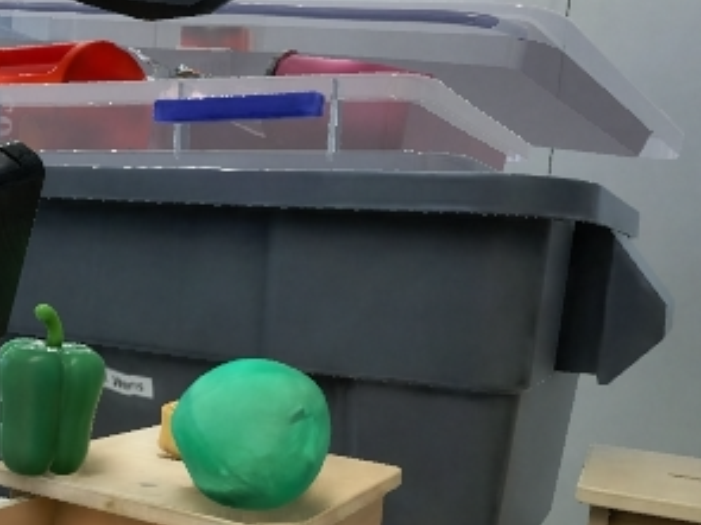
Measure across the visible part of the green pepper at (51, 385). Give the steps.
Physical span: about 7.3 cm
Endpoints: (51, 306), (51, 472)
Span in pixels = 472 - 306 = 166 px
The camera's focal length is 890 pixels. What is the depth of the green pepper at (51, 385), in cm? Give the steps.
Distance = focal length * physical span / span in pixels = 890 * 7.3 / 166 = 39.1 cm
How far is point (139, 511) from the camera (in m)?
0.37
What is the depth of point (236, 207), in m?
0.56
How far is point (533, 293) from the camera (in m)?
0.50
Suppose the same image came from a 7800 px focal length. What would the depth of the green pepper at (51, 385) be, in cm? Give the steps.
Distance = focal length * physical span / span in pixels = 7800 * 7.3 / 166 = 343.0 cm
